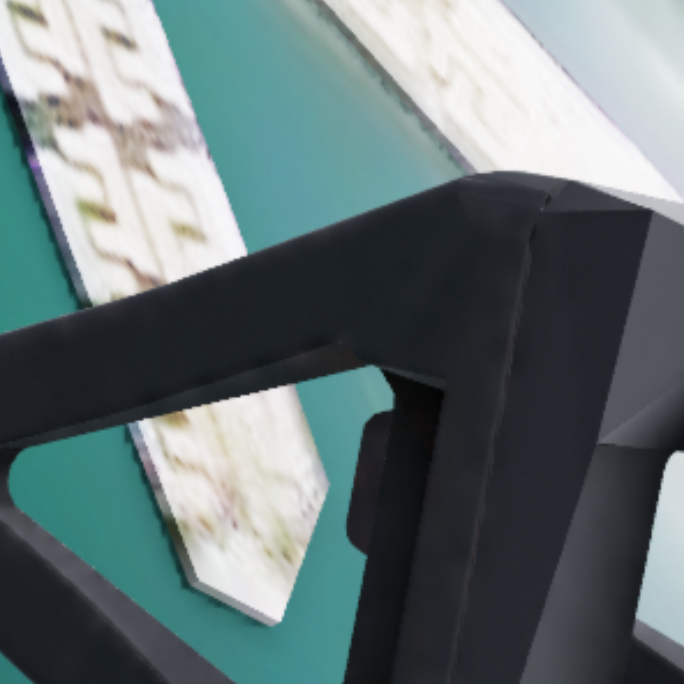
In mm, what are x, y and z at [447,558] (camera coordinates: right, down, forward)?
(8, 17, 307)

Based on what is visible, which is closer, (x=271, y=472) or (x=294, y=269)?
(x=294, y=269)

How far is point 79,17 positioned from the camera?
656 millimetres

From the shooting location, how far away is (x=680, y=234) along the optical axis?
305mm

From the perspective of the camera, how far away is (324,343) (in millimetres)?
321

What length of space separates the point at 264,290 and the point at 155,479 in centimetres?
28.2

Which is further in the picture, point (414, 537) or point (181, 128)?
point (181, 128)

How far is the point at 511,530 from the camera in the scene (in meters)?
0.306

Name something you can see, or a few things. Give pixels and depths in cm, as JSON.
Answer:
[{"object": "short patterned strip", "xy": [109, 40], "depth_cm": 66.1}]

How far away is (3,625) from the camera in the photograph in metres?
0.347

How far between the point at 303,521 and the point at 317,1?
138 mm

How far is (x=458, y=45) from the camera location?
0.783m

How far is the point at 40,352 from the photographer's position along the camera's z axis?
34.7 cm

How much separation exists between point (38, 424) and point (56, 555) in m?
0.012

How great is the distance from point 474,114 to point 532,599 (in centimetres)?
47.4

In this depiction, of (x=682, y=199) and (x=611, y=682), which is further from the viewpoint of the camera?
(x=682, y=199)

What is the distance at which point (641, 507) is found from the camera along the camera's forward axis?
0.319 meters

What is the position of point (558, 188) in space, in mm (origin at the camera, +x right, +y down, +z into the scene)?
(17, -12, 309)
